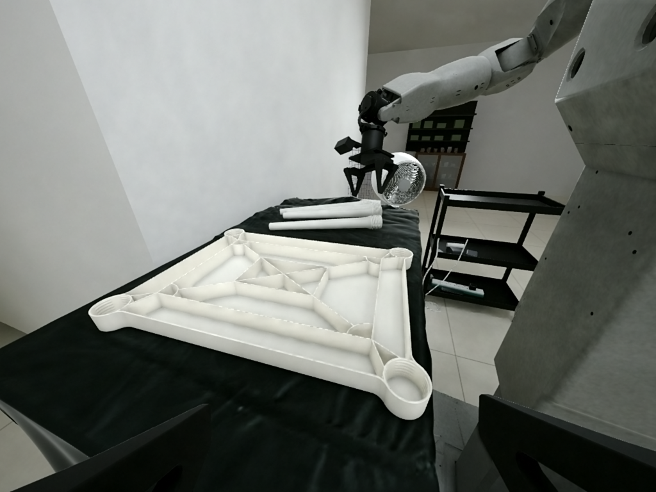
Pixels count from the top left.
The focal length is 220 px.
how far the power strip at <460, 289> from the white table leg at <334, 214>
45.1 in
how far the black trolley at <498, 293> from the spot at <150, 161>
77.7 in
how far the spot at <655, 104> from the spot at <225, 444>
19.7 in
how far the spot at <625, 267> from the spot at <496, 316>
62.1 in
how far the spot at <360, 178> from the spot at <200, 359>
21.6 in
